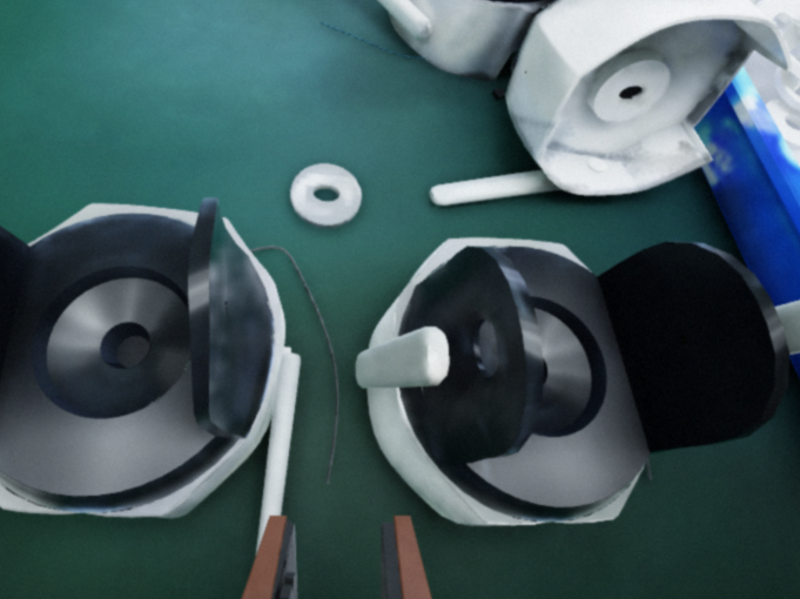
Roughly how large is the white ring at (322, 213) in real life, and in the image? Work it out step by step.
Physical span ≈ 4.3 cm
Opposite edges: (290, 195), (361, 195)
Span in the image = 361 - 290 = 71 px
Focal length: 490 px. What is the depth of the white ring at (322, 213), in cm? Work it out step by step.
Depth = focal length * physical span / span in the image = 490 * 4.3 / 71 = 29.7 cm
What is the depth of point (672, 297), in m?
0.173
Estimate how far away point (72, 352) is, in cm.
18.1
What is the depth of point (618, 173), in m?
0.319
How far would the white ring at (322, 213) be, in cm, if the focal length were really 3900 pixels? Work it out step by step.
Depth = focal length * physical span / span in the image = 3900 * 4.3 / 71 = 236.2 cm
